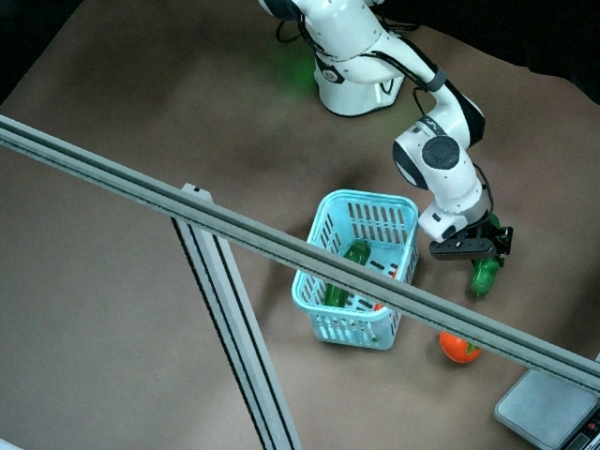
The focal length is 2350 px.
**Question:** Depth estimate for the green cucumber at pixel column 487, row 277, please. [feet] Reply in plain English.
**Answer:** Around 14.6 ft.

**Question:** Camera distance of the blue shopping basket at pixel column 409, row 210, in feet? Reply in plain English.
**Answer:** Roughly 14.6 ft from the viewpoint.

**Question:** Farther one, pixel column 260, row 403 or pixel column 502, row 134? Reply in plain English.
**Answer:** Pixel column 502, row 134 is the more distant one.

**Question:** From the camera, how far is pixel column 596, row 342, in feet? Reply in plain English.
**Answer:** The camera is 14.3 ft from pixel column 596, row 342.

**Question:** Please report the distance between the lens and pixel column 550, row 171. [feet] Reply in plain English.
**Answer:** It's about 15.1 ft away.

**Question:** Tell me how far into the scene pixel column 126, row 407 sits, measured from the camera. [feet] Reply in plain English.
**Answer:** 14.7 ft from the camera.

